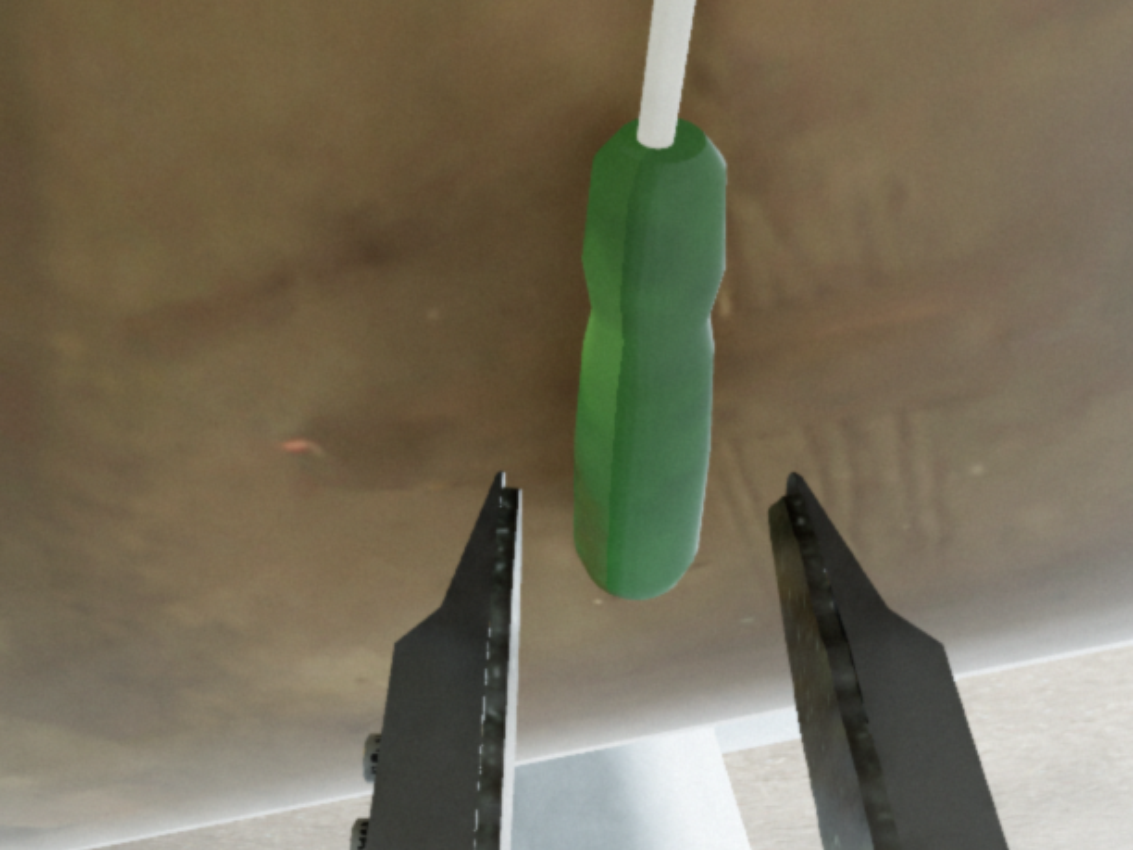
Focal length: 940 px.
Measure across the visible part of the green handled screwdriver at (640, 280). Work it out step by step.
Actual span ≈ 1.9 cm
Opposite edges: (585, 278), (720, 283)
Span in the image = √((720 − 585)² + (283 − 278)²) = 135 px
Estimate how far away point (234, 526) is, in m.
0.202
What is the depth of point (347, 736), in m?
0.276
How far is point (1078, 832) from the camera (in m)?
1.697
